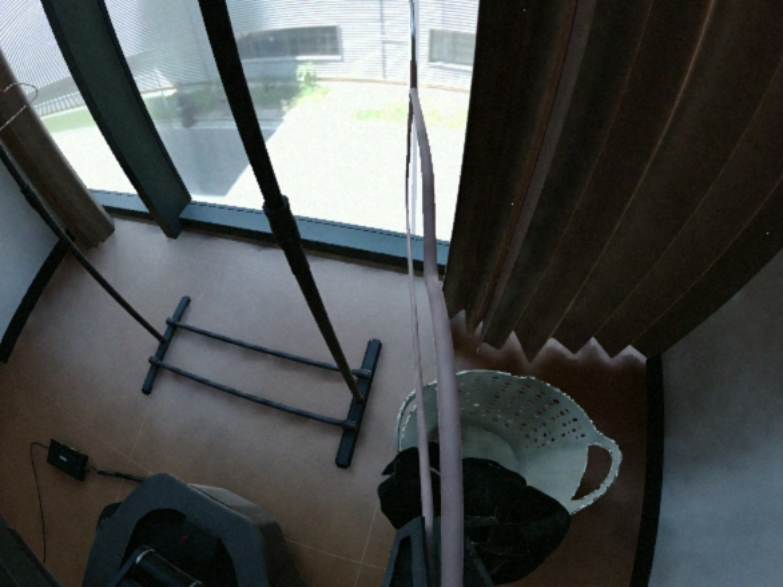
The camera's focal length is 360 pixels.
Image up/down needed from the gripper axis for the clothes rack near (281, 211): up
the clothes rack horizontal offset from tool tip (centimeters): 12.4 left
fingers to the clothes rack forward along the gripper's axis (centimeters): 25.9
